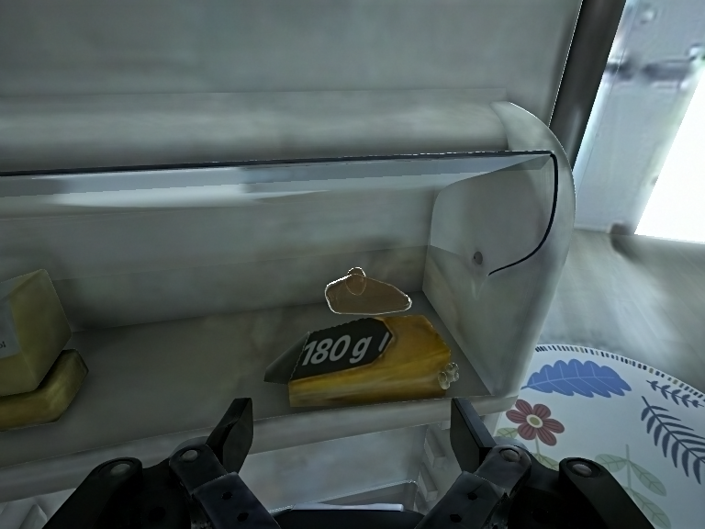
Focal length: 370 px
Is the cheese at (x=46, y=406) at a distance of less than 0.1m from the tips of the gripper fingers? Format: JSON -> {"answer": false}
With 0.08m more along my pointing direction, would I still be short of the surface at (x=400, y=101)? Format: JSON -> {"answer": false}
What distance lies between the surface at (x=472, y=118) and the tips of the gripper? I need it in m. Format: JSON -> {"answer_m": 0.153}
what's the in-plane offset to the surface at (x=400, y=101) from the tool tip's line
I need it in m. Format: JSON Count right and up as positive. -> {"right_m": 0.026, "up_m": 0.148}
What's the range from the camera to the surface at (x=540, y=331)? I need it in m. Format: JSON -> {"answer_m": 0.191}
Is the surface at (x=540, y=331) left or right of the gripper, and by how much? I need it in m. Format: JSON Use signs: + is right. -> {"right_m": 0.099}
